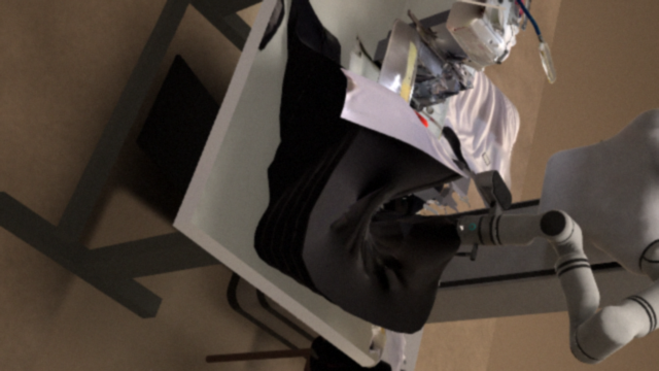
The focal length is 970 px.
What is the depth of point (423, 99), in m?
2.048
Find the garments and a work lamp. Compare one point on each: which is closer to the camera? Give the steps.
Garments: pixel (403, 285), depth ~ 169.1 cm
Work lamp: pixel (549, 66), depth ~ 187.5 cm
Depths: 169.1 < 187.5
Closer: garments
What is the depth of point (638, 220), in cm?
183.3
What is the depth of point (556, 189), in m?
1.989
